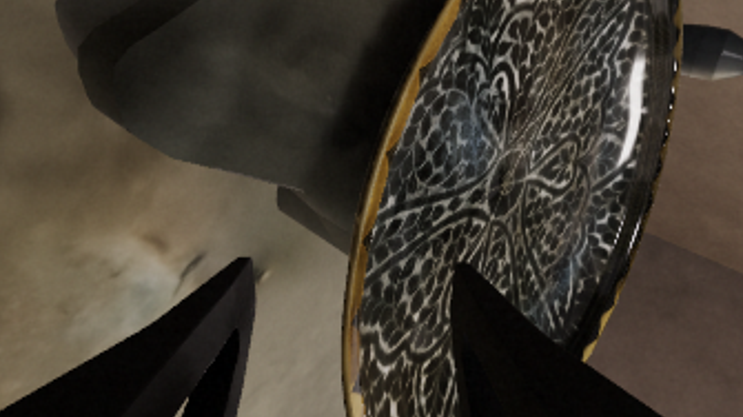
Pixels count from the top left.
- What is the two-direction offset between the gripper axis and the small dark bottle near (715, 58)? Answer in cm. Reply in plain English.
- Move 28.4 centimeters right and 5.5 centimeters down.
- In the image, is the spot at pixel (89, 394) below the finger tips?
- Yes.
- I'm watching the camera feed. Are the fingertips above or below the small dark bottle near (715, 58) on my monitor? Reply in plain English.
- In the picture, the fingertips are below the small dark bottle near (715, 58).
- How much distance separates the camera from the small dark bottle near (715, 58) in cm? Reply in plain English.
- 42.8 centimeters or so.
